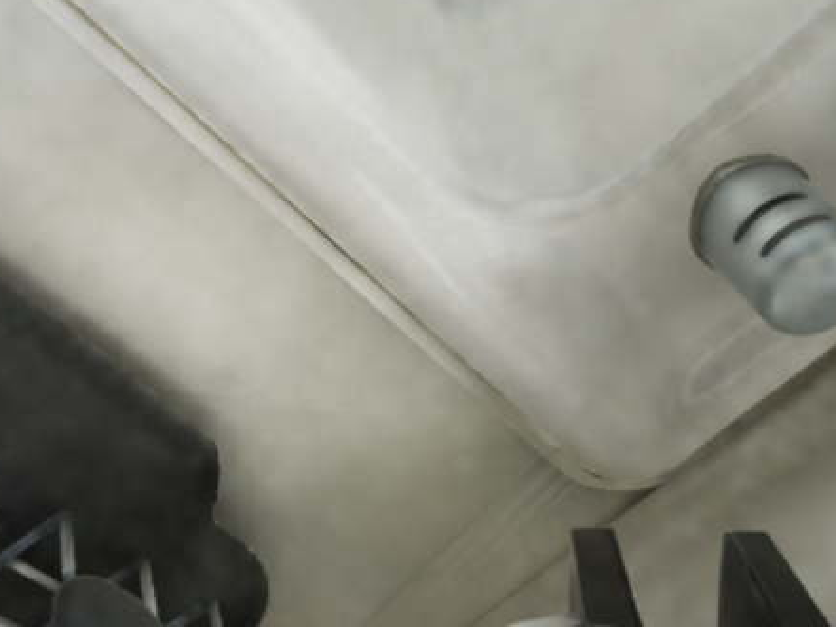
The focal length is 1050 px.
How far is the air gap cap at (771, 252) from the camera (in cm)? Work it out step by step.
Real size ≈ 4.0 cm
Edge pixels: (735, 289), (826, 198)
Size in the image = √((826 - 735)² + (289 - 198)²) = 129 px
Distance from the camera = focal length · real size / size in the image = 1050 · 4.0 / 129 = 32.6 cm
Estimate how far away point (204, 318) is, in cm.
36.0
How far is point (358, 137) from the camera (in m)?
0.318
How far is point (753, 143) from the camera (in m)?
0.360
